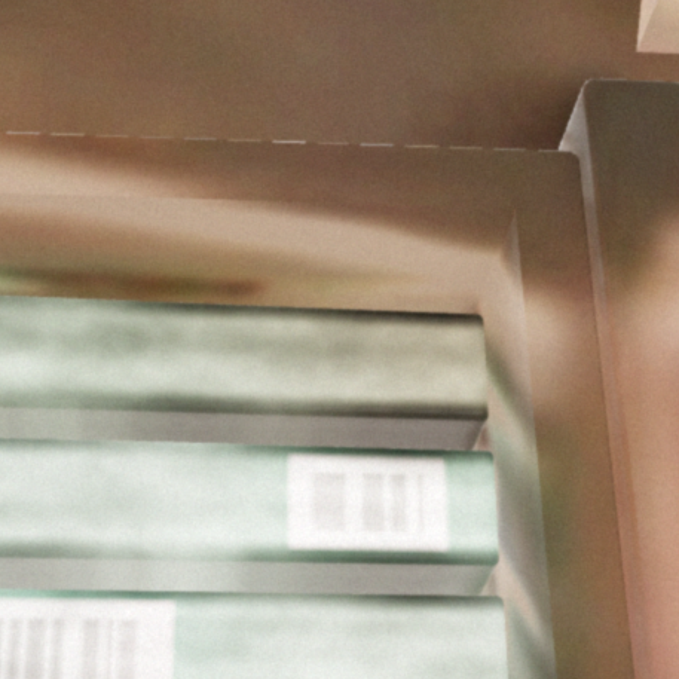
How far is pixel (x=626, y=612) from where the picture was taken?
roughly 0.255 metres
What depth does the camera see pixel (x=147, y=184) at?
roughly 0.280 metres
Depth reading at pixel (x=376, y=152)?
roughly 0.287 metres
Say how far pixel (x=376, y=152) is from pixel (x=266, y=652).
roughly 0.085 metres
